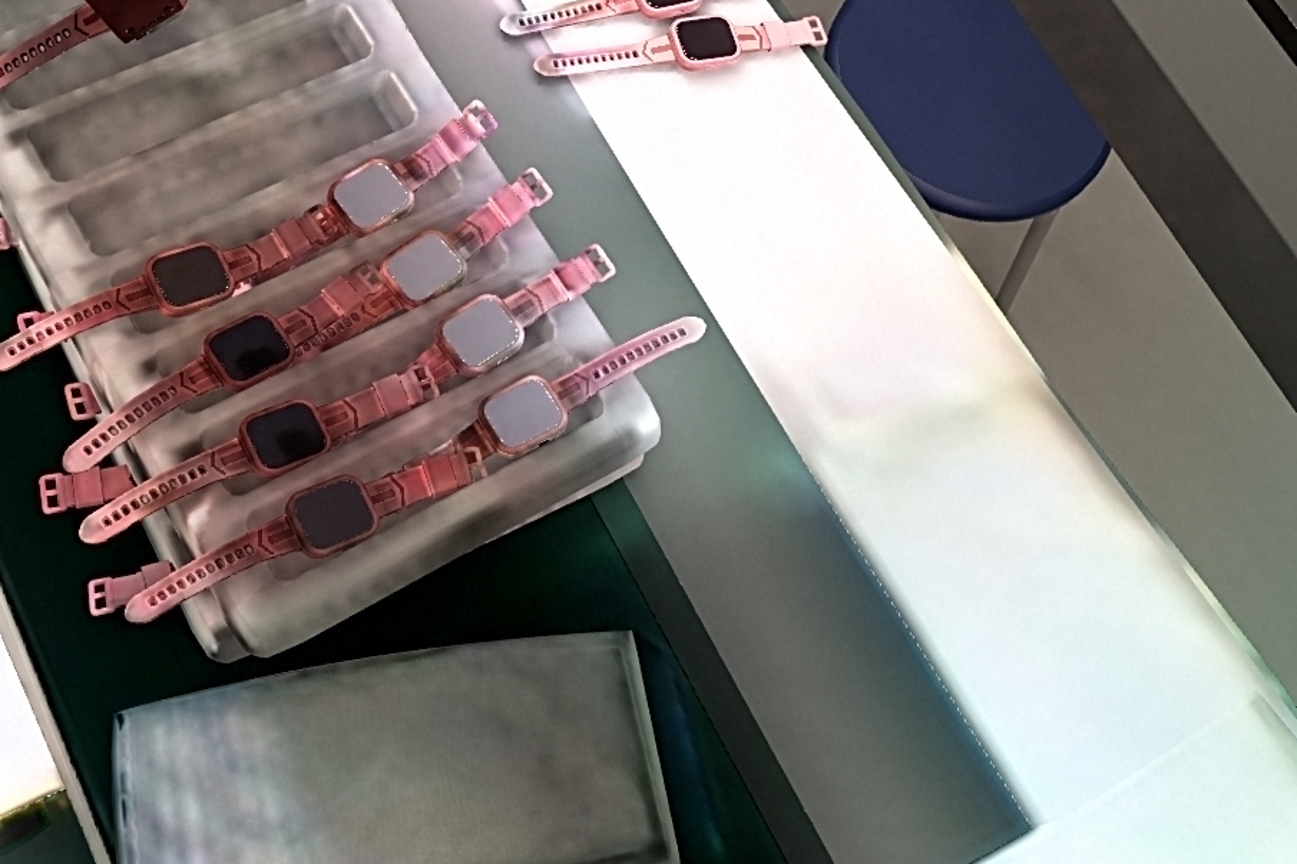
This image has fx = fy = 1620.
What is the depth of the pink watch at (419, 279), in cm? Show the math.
Real size ≈ 4.3 cm
Edge pixels: (400, 246), (431, 299)
Size in pixels = √((431 - 400)² + (299 - 246)²) = 61 px
Depth = focal length · real size / size in pixels = 1620 · 4.3 / 61 = 114.2 cm
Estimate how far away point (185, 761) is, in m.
0.946
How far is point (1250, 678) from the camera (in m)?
1.115
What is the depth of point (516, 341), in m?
1.052
